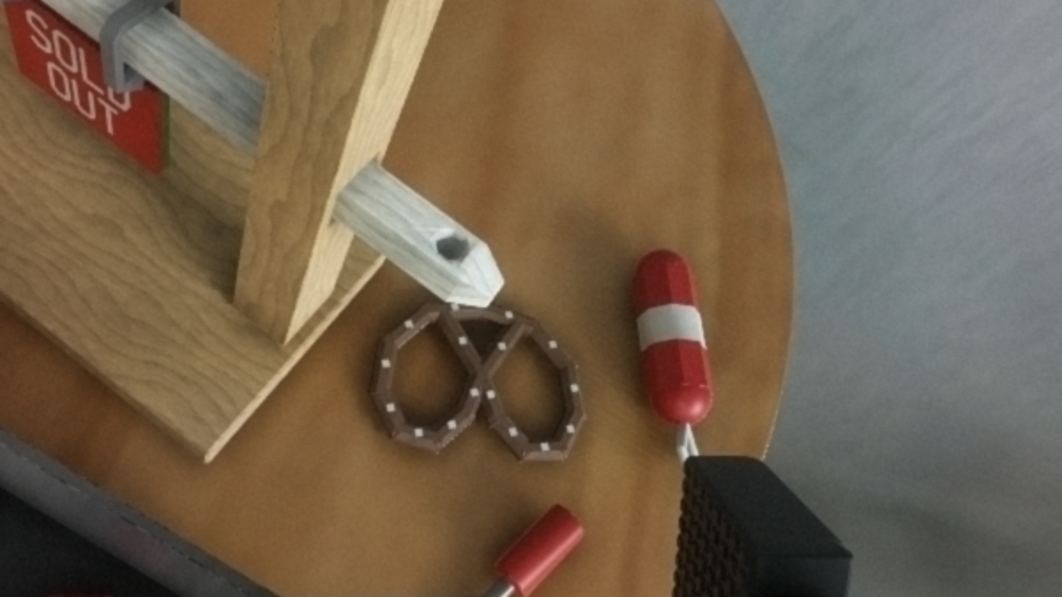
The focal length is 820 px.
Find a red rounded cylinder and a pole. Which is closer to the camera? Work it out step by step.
Red rounded cylinder: at (654, 297), depth ≈ 31.2 cm
Pole: at (467, 276), depth ≈ 19.8 cm
Comparison: 19.8 < 31.2
Closer: pole
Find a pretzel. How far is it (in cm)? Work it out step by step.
Location: (566, 366)
Opposite edges: (372, 366), (581, 391)
Span in pixels = √((581 − 372)² + (391 − 366)²) = 210 px
Actual span ≈ 7.7 cm
Depth = focal length × actual span ÷ span in pixels = 820 × 7.7 ÷ 210 = 30.1 cm
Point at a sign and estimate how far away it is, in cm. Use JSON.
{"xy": [91, 98], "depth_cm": 24.9}
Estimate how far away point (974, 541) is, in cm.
81.0
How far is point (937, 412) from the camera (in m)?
0.706
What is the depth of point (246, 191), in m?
0.293
